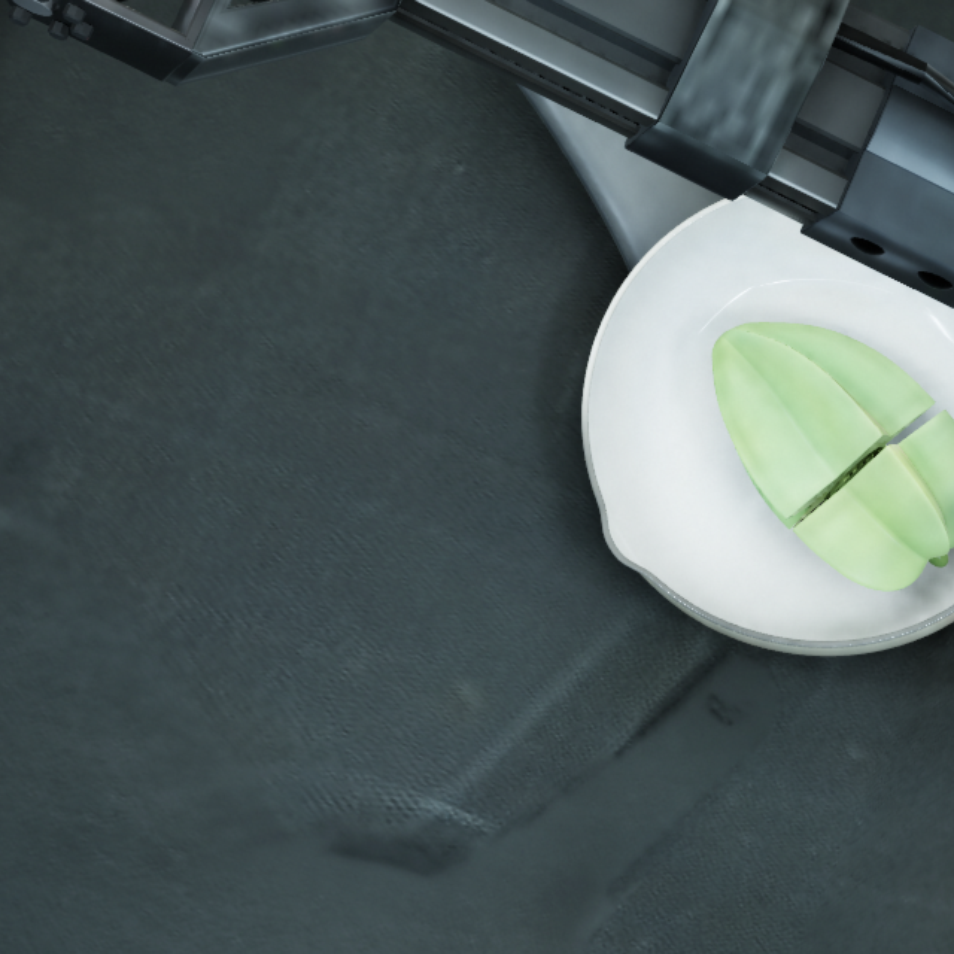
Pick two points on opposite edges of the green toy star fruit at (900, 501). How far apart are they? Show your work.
Physical size: about 3.1 cm
Endpoints: (860, 461), (949, 550)
Apparent size = sqrt((949 - 860)^2 + (550 - 461)^2) = 126 px
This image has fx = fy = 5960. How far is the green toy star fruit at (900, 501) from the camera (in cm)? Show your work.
Distance = focal length * physical size / apparent size = 5960 * 3.1 / 126 = 146.6 cm
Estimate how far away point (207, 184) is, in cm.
152.0
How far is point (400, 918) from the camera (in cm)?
145.8
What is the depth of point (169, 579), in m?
1.49
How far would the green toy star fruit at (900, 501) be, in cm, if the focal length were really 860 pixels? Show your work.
Distance = focal length * physical size / apparent size = 860 * 3.1 / 126 = 21.2 cm
